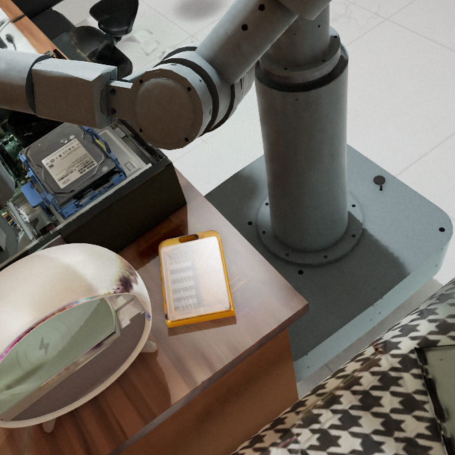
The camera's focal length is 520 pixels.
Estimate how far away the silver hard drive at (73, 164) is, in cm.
78.0
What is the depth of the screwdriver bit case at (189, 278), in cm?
73.0
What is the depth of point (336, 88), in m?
0.876
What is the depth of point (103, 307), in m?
0.617
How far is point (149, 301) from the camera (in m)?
0.609
